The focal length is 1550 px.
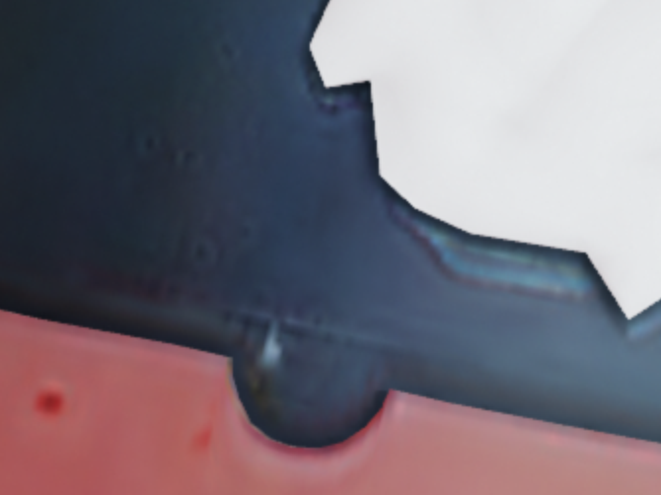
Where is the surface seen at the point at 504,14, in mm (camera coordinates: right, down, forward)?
(38, -51, 339)

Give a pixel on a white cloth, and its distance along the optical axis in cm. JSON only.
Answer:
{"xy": [654, 6], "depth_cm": 33.1}

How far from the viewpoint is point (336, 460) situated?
1.131ft

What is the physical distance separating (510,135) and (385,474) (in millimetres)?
80

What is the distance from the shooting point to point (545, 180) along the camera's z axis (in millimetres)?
337

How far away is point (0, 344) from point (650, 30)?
16.3 centimetres

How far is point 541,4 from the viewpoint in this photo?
0.335 m

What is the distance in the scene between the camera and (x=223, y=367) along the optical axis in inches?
13.85

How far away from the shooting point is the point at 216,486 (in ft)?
1.145

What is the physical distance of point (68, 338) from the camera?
0.359 metres

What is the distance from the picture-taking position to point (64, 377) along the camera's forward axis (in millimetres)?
358

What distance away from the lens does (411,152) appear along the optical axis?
0.345 meters

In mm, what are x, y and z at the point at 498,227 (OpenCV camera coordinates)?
(37, -4, 341)

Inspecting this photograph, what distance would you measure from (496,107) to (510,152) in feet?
0.036
